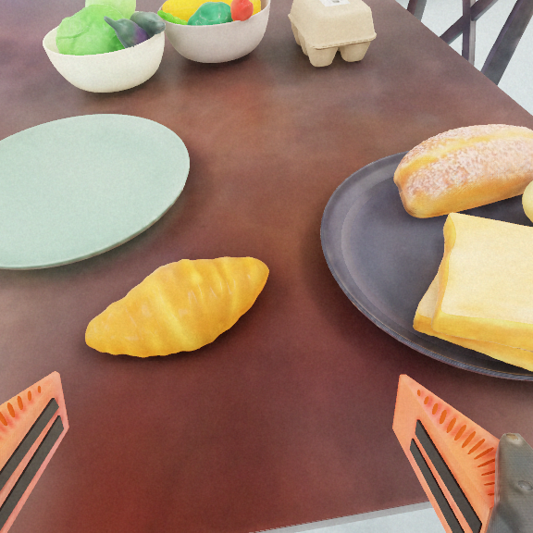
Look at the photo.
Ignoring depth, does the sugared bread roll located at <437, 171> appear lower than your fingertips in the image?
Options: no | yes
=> no
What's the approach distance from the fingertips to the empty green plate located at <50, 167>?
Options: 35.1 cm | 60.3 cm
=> 35.1 cm
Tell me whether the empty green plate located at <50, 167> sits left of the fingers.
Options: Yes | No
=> Yes
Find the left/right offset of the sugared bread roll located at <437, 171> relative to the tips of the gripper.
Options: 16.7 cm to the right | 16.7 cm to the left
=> 16.7 cm to the right
